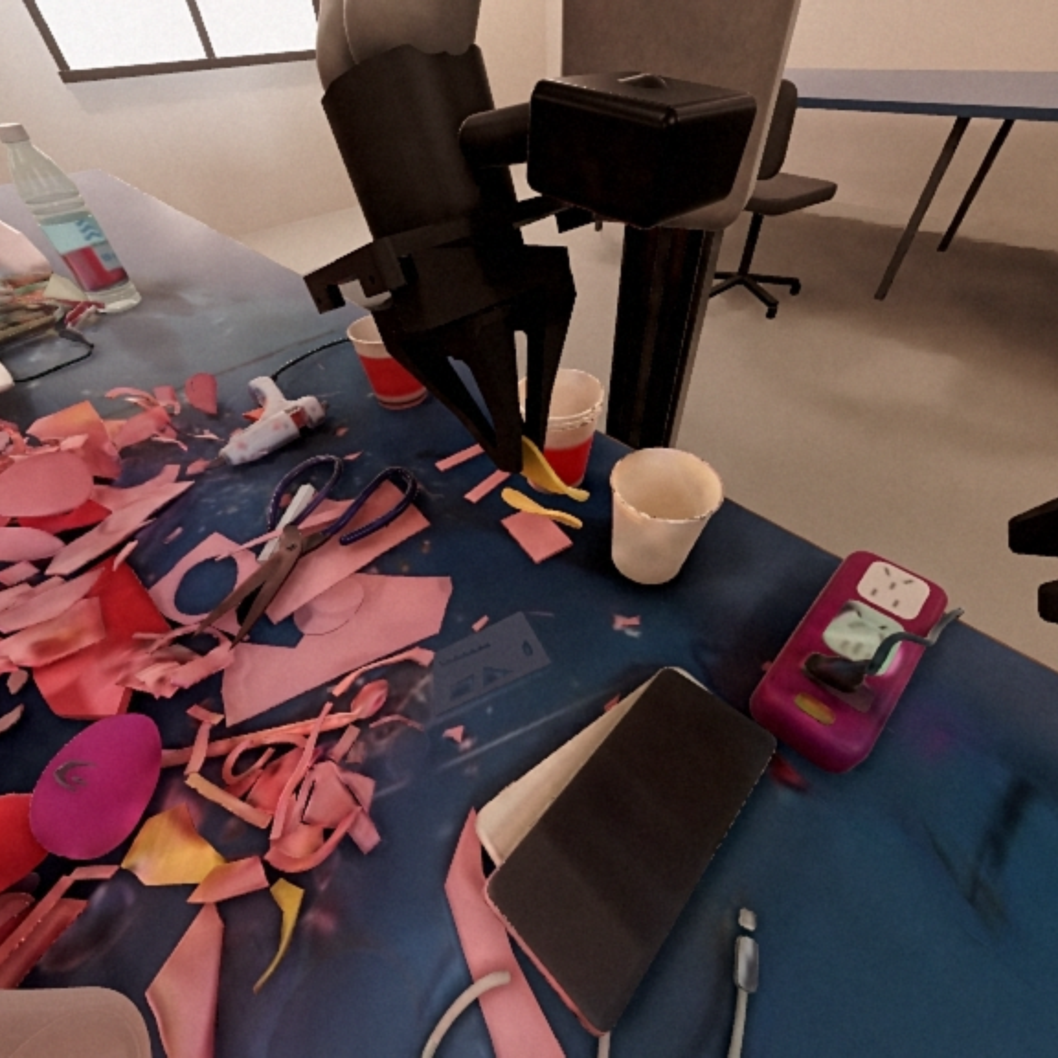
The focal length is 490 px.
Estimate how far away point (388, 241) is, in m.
0.142
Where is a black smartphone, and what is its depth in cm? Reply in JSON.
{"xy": [687, 794], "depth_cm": 24.2}
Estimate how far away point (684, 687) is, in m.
0.283
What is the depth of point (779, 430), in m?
1.696
